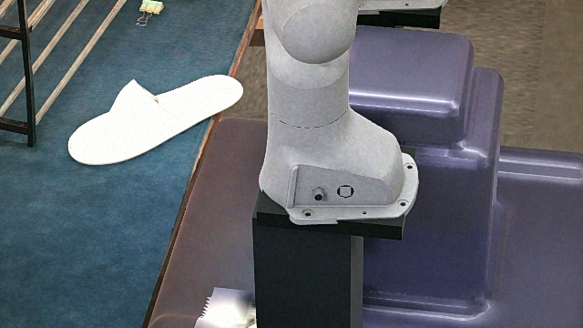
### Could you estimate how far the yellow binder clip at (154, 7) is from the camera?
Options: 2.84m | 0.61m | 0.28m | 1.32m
2.84m

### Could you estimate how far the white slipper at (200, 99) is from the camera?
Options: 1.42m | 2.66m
2.66m

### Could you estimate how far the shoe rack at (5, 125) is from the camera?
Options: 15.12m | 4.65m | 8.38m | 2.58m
2.58m

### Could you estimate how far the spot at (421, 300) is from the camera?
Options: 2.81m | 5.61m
2.81m

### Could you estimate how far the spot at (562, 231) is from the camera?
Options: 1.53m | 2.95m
2.95m

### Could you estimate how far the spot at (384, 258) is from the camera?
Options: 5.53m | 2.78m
2.78m

